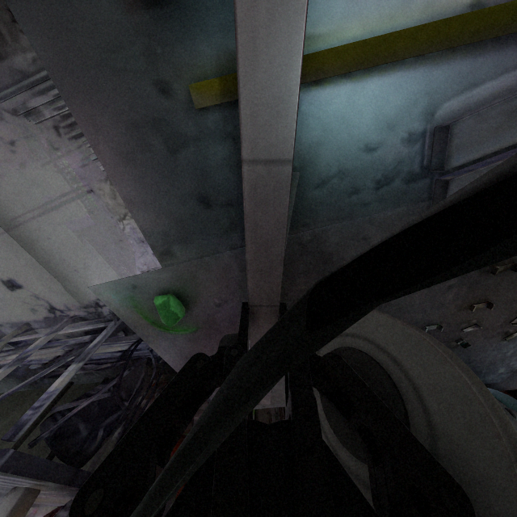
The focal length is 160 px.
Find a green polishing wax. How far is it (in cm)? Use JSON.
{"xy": [166, 306], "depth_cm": 15.3}
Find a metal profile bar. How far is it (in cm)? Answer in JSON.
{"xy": [261, 81], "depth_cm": 6.3}
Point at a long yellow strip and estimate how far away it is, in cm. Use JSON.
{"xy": [379, 48], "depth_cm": 7.5}
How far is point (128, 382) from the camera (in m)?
1.335
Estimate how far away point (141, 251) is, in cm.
108.9
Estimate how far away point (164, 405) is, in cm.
7.3
